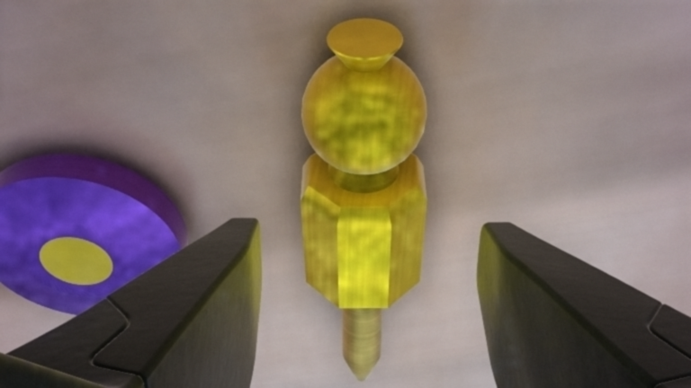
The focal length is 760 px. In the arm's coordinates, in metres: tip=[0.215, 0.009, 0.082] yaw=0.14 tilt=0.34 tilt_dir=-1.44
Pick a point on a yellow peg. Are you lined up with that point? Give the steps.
Yellow peg: pixel (378, 179)
Where the gripper would land: (369, 232)
Gap right in the image ≈ 0.002 m
Gap up in the image ≈ 0.006 m
Image right, in the arm's axes = (cos(yaw), sin(yaw)) = (cos(0.14), sin(0.14)) = (0.990, 0.140)
Image up, in the arm's axes = (-sin(yaw), cos(yaw)) = (-0.140, 0.990)
Move = gap right × image right + gap up × image up = 0.002 × (0.990, 0.140) + 0.006 × (-0.140, 0.990) = (0.001, 0.006) m
New position = tip + move = (0.215, 0.009) + (0.001, 0.006) = (0.216, 0.015) m
Length of the move = √(0.001² + 0.006²) = 0.006 m
Lined up (within 0.02 m)? 0.006 < 0.02, so yes
